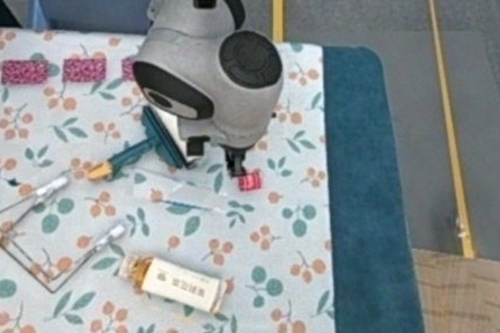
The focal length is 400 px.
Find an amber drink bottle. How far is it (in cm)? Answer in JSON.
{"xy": [156, 276], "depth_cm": 69.7}
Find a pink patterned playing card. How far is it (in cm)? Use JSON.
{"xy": [12, 73], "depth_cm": 82.7}
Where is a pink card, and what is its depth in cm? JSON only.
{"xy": [83, 68], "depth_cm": 85.6}
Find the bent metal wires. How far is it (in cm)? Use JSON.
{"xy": [116, 232], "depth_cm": 73.5}
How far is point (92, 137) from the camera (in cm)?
81.4
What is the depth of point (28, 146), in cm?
78.8
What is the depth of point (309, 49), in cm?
96.8
